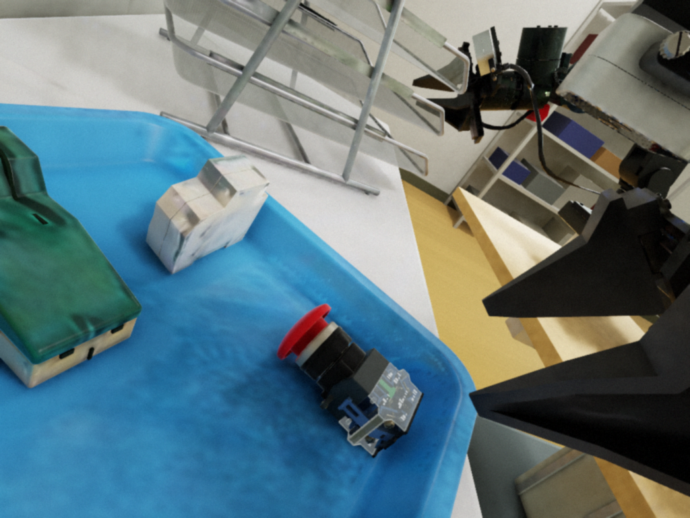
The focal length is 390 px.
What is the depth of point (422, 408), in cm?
23.3
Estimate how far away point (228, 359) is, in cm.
19.8
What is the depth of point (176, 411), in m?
0.166
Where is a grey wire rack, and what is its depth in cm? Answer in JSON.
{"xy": [249, 44], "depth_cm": 34.3}
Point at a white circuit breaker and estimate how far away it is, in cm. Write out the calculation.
Location: (230, 206)
Opposite edges: (153, 250), (262, 173)
Apparent span = √((262 - 153)² + (250 - 173)²) = 133 px
Actual span ≈ 7.8 cm
Depth = focal length × actual span / apparent span = 390 × 7.8 / 133 = 22.9 cm
